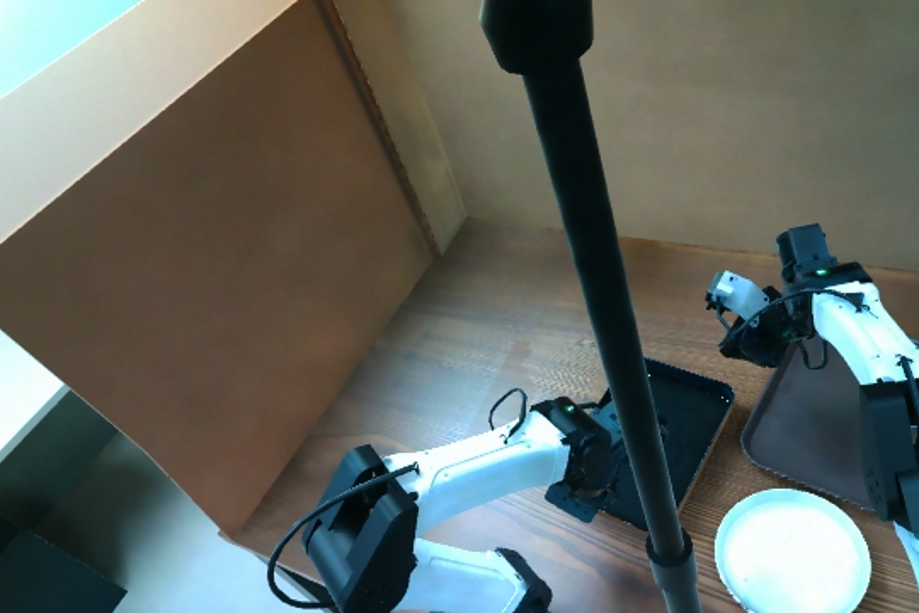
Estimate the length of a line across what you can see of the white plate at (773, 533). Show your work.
Real size ≈ 18.4 cm
Opposite edges: (714, 550), (867, 550)
Size in the image = 867 - 714 = 153 px
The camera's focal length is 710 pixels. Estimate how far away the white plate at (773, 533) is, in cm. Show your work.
Distance = focal length · real size / size in the image = 710 · 18.4 / 153 = 85.4 cm
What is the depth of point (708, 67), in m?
1.074
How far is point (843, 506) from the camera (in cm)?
94.8
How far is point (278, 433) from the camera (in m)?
1.216
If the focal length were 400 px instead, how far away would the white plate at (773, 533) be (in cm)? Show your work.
Distance = focal length · real size / size in the image = 400 · 18.4 / 153 = 48.1 cm
